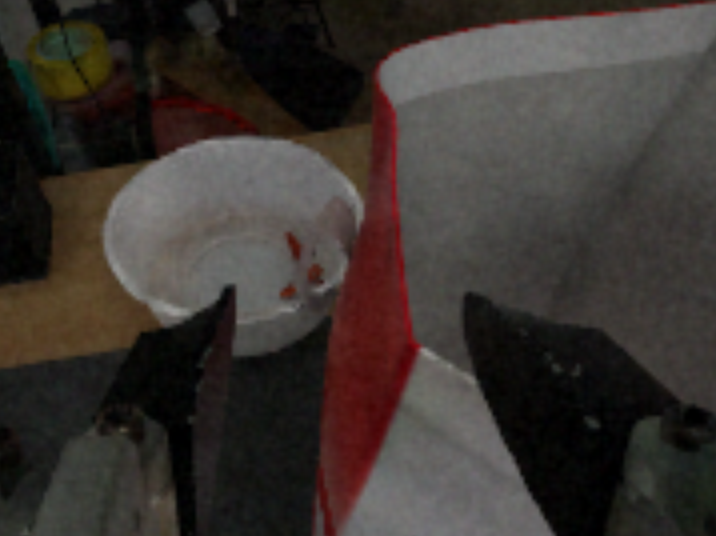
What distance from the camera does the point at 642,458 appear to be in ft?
0.228

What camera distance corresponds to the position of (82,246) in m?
0.639

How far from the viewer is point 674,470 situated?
6.6 centimetres

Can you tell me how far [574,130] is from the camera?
324 millimetres

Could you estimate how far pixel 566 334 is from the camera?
0.099m

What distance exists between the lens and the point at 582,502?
76 millimetres

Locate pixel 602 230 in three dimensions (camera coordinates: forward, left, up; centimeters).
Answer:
(41.8, -14.3, 1.7)

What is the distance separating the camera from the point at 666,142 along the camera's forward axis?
0.348 metres

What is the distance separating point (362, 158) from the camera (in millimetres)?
758

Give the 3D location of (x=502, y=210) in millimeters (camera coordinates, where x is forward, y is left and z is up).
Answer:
(348, -69, 26)

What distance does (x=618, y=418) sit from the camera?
77mm
